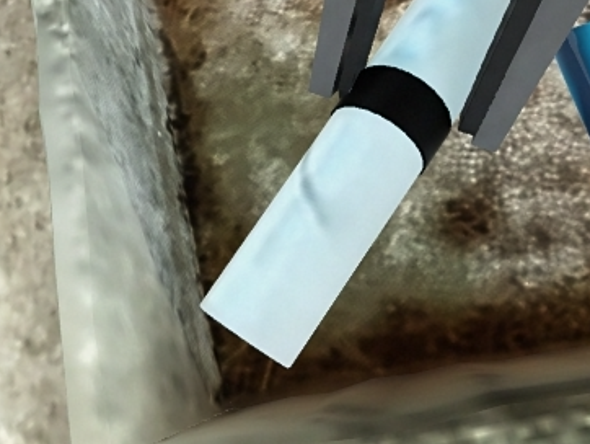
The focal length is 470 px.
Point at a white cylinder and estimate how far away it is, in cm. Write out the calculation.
Position in the image: (393, 103)
Edges: (348, 93), (436, 153)
Size in the image = √((436 − 348)² + (153 − 93)²) = 107 px
Actual size ≈ 1.8 cm
Depth = focal length × actual size / size in the image = 470 × 1.8 / 107 = 7.9 cm
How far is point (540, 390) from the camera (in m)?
0.079
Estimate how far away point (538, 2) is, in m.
0.065
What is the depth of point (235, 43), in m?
0.165
